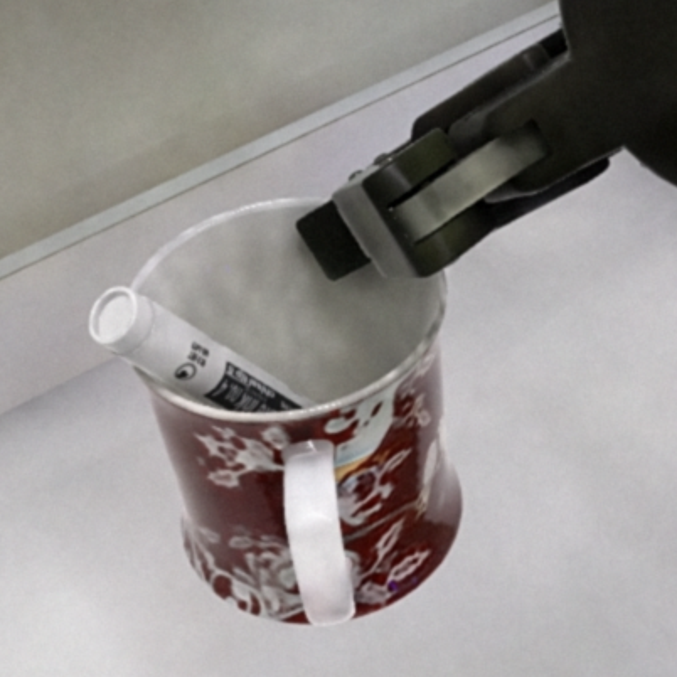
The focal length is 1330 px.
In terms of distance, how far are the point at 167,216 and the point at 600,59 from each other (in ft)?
2.126

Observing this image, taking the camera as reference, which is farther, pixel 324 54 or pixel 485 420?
pixel 324 54

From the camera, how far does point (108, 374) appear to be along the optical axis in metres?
0.931

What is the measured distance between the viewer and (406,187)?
301 mm

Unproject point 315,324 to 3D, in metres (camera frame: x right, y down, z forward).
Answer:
(-0.007, -0.004, 0.432)

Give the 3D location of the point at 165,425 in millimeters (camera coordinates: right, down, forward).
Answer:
(-48, 24, 370)

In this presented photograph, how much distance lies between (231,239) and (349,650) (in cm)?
38.5

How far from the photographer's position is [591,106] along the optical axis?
0.291m

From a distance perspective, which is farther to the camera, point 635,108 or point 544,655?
point 544,655

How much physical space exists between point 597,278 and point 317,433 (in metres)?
0.636

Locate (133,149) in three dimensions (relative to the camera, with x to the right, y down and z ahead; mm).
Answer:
(-138, -127, 901)

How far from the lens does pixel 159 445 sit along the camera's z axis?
0.872m

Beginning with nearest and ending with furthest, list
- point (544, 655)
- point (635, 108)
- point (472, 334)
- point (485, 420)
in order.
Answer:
point (635, 108) → point (544, 655) → point (485, 420) → point (472, 334)

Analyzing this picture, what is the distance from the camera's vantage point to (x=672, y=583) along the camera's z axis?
29.27 inches

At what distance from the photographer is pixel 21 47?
2.683 ft

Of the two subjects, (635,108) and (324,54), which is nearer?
(635,108)

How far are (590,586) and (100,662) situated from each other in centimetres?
28.2

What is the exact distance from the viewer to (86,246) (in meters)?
0.884

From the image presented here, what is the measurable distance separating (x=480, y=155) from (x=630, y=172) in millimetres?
766

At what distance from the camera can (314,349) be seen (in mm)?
439

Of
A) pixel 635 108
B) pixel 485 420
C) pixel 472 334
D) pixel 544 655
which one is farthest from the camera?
pixel 472 334

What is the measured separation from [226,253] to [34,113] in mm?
478

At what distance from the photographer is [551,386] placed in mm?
873
